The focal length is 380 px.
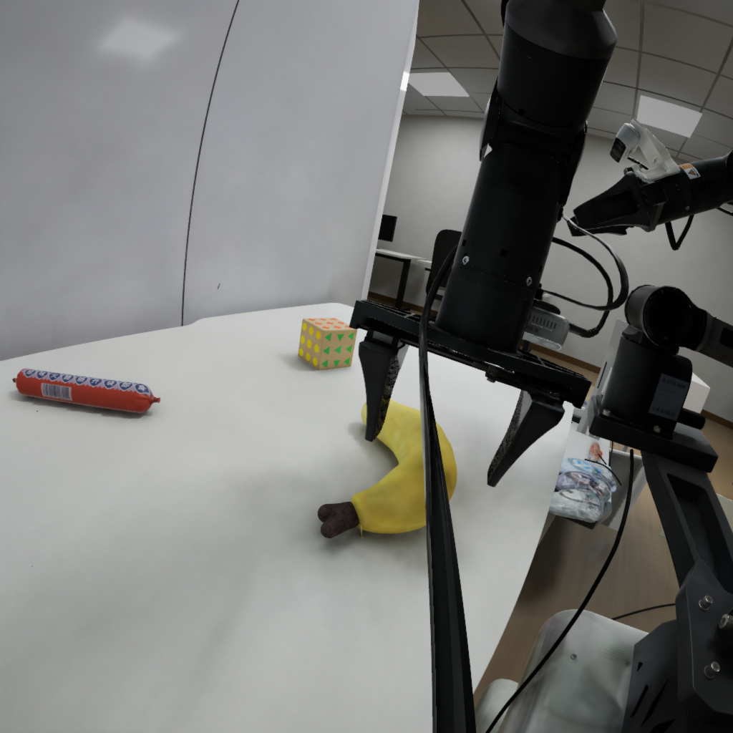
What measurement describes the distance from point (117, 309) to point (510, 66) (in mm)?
572

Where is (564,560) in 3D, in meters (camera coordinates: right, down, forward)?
(0.743, 0.727, 1.158)

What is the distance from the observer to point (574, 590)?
3.329 ft

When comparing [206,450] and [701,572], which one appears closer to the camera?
[701,572]

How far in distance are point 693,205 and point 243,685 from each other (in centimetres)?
53.2

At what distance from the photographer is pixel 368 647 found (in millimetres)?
158

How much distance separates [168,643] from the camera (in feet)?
0.434

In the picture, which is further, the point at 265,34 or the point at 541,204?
the point at 265,34

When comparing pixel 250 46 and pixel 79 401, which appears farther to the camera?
pixel 250 46

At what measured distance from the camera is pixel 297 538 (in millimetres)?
225

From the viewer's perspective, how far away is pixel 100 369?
0.374 metres

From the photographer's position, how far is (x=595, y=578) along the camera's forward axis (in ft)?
3.497

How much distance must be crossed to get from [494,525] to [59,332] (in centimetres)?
58.2

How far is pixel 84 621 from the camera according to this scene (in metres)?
0.123

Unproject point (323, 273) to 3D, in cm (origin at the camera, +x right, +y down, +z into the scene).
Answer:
(-10.2, -21.8, 86.8)

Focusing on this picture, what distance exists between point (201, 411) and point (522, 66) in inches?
14.63

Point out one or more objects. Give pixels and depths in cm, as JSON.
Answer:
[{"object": "red wrapped sausage stick", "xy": [99, 389], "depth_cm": 29.2}, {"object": "patterned cube", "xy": [321, 345], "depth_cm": 48.4}]

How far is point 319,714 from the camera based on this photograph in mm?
118
